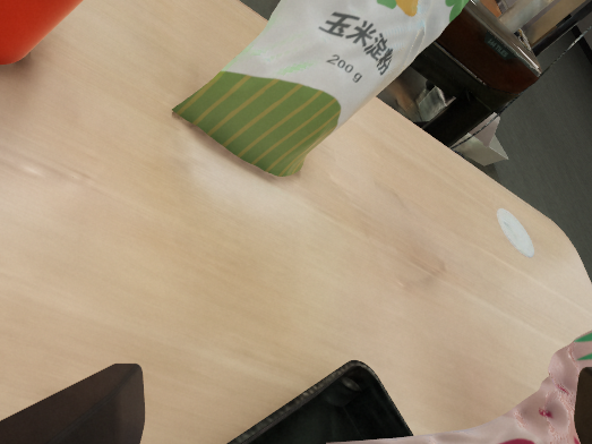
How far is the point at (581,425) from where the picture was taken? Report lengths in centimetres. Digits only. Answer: 11
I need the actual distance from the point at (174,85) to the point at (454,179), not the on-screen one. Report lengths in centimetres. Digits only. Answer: 45
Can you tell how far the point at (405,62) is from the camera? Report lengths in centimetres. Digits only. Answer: 57
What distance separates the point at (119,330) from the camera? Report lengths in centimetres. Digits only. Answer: 40
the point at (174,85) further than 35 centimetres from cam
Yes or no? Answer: yes
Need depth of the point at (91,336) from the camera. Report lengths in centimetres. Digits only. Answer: 39
